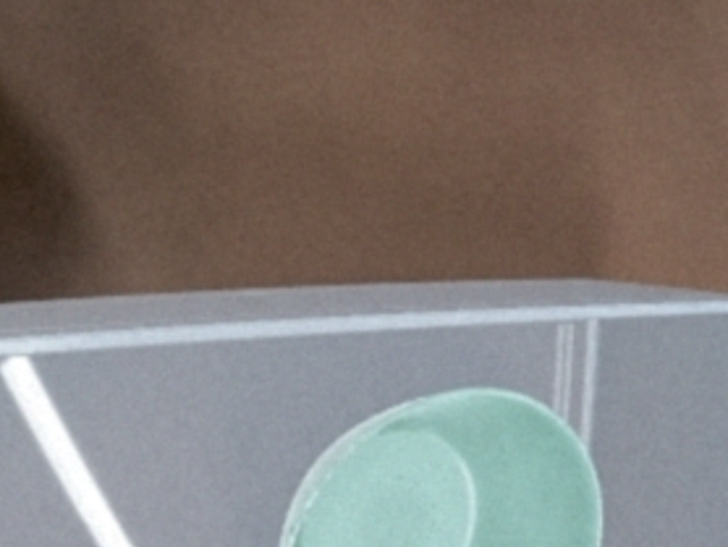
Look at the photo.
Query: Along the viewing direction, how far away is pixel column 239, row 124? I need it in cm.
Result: About 25.6 cm.
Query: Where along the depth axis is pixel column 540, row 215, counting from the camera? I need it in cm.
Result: About 30.8 cm.
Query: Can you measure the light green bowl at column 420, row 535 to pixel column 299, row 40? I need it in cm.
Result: About 18.3 cm.
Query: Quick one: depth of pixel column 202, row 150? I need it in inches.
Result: About 9.9 in.
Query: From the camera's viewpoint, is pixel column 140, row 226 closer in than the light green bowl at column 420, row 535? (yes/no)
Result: Yes.
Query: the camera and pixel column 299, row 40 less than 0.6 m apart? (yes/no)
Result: Yes.
